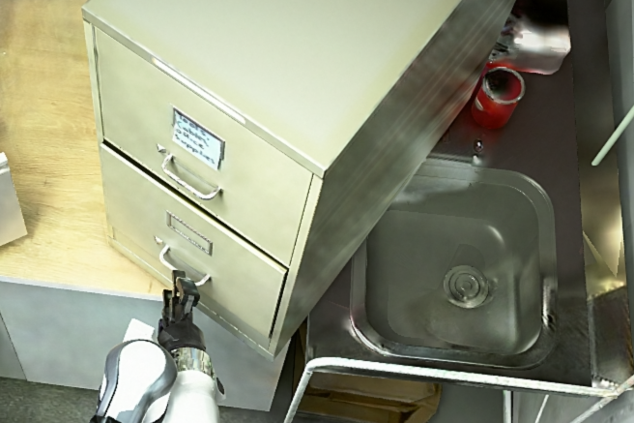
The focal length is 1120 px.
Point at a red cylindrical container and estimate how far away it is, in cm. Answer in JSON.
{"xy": [501, 96], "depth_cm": 219.4}
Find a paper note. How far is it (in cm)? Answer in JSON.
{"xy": [208, 147], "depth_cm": 149.4}
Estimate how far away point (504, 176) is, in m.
2.24
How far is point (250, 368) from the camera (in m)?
2.47
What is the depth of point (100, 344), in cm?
243.4
